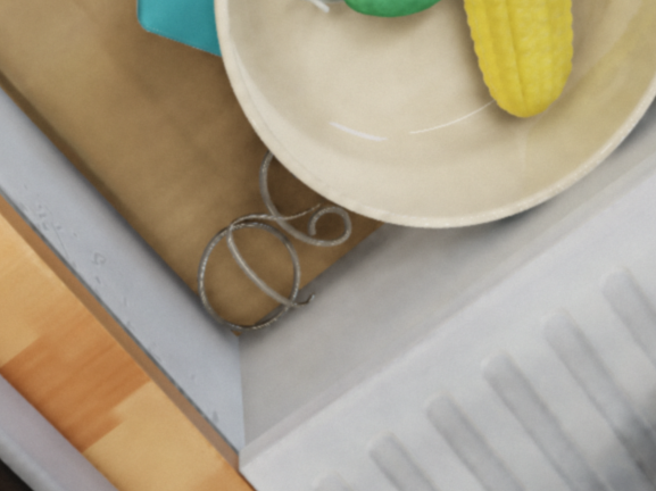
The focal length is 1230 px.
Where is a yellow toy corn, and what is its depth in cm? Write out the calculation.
Location: (509, 50)
Edges: (469, 25), (571, 17)
Span in the image = sqrt((571 - 469)^2 + (25 - 17)^2) = 102 px
Actual span: about 2.9 cm
Depth = focal length * actual span / span in the image = 1230 * 2.9 / 102 = 35.0 cm
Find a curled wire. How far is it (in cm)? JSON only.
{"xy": [305, 238], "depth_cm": 39.0}
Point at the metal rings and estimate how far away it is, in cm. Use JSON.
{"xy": [245, 327], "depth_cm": 40.2}
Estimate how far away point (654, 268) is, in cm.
31.0
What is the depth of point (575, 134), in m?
0.348
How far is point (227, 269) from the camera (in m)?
0.395
